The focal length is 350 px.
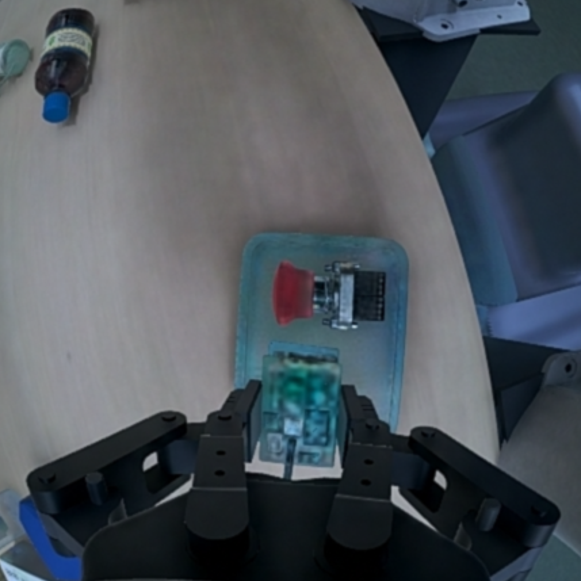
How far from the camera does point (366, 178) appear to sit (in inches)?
10.39

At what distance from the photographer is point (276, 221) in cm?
27.0

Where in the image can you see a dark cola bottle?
(68,48)

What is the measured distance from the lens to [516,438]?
225 millimetres

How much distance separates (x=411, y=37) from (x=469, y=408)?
0.343 metres

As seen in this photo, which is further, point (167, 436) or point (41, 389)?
point (41, 389)

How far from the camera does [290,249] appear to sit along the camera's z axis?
0.235 metres

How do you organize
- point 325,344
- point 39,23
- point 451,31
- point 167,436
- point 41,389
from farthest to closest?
point 39,23 > point 41,389 > point 451,31 > point 325,344 > point 167,436

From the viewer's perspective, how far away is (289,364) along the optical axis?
14.6cm

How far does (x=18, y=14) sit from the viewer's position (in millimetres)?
342

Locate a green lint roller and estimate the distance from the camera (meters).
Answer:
[0, 54], 0.271 meters

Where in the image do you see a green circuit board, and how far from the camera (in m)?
(312,409), 0.144 m

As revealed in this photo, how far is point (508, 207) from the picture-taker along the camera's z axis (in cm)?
39.8

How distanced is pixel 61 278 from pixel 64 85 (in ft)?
0.653

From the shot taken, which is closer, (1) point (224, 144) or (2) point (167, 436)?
(2) point (167, 436)

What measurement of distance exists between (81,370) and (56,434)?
8.6 centimetres

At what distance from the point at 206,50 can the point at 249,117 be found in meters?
0.102

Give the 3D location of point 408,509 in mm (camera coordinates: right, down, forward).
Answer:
(99, 186, 246)

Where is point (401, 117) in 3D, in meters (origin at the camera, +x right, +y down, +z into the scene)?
(0.094, -0.147, 0.263)

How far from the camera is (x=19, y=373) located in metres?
0.293
